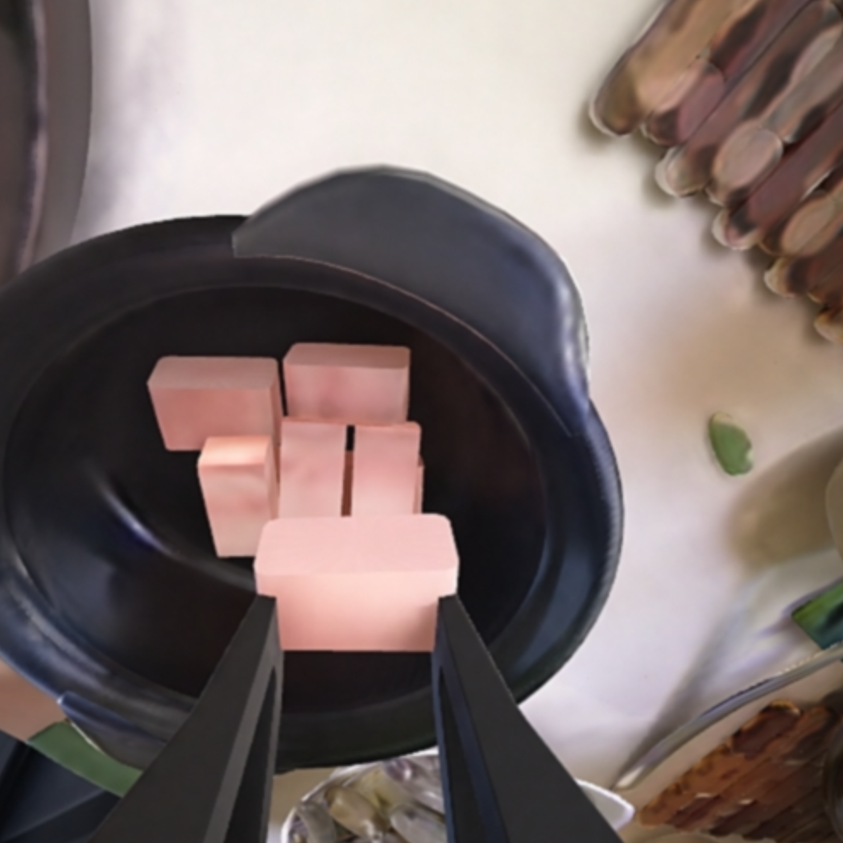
Approach-axis distance from fingertips to the reddish-brown trivet at x=779, y=797, please.
Around 5.3 centimeters forward.
Could you tell me how far to the left or right the reddish-brown trivet at x=779, y=797 is from the fingers?
That's 27.4 centimeters right.
